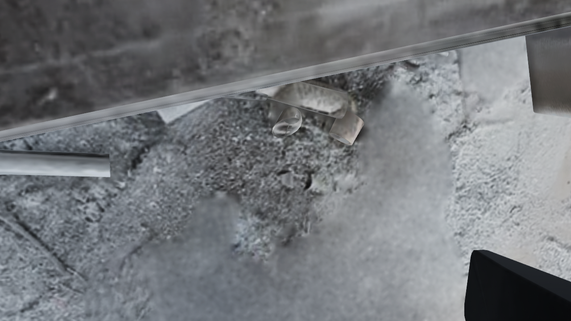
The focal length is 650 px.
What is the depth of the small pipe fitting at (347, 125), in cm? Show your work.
Actual size: about 4.7 cm
Edge pixels: (338, 140), (354, 114)
Size in pixels = sqrt((354 - 338)^2 + (140 - 114)^2) = 31 px
Distance = focal length * actual size / size in pixels = 650 * 4.7 / 31 = 98.5 cm
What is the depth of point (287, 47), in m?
0.246
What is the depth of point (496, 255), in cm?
11.1
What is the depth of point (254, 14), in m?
0.242
